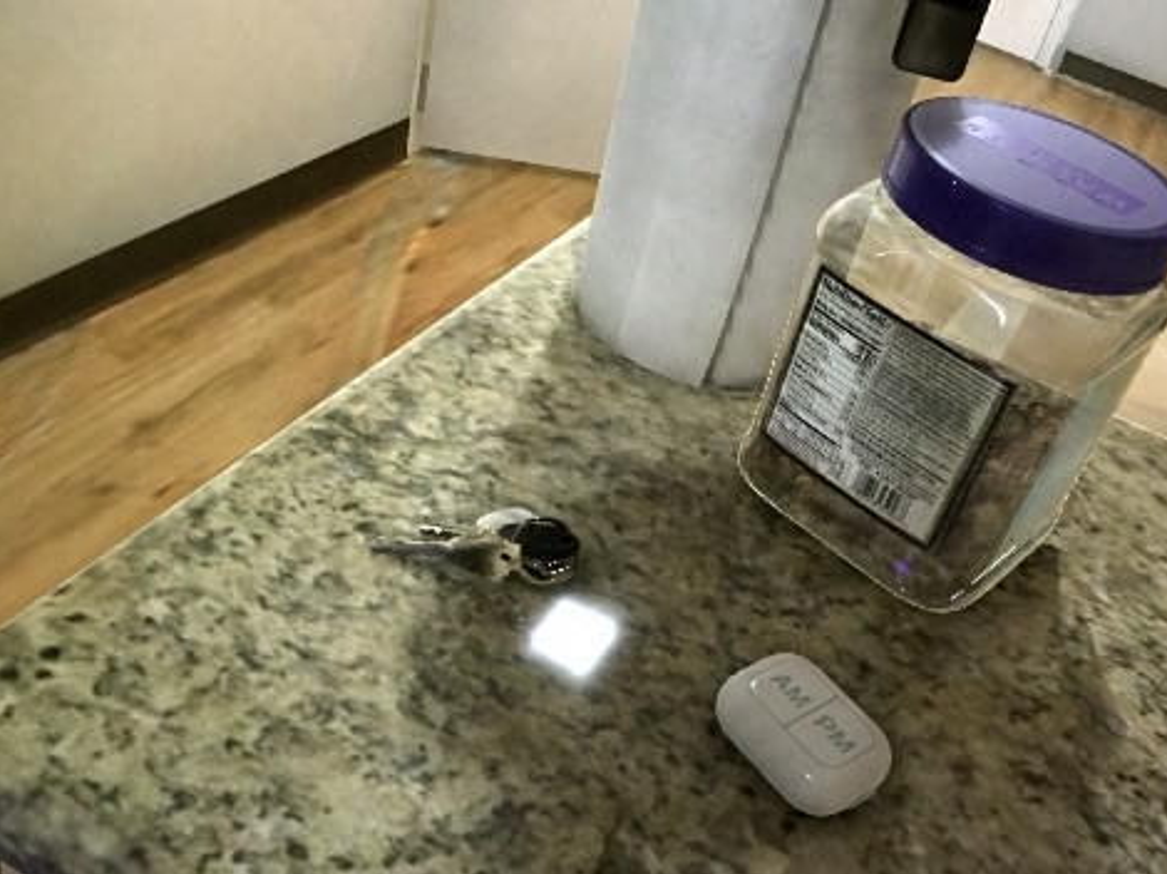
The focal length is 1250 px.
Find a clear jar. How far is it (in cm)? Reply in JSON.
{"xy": [979, 368], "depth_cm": 45.1}
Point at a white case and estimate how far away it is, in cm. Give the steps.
Location: (838, 770)
Opposite edges: (740, 671), (866, 797)
Apparent size = sqrt((866 - 740)^2 + (797 - 671)^2) = 178 px
Real size ≈ 5.9 cm
Depth = focal length * real size / apparent size = 1250 * 5.9 / 178 = 41.4 cm
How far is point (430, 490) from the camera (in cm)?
50.5
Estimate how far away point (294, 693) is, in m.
0.411
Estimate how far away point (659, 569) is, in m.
0.500
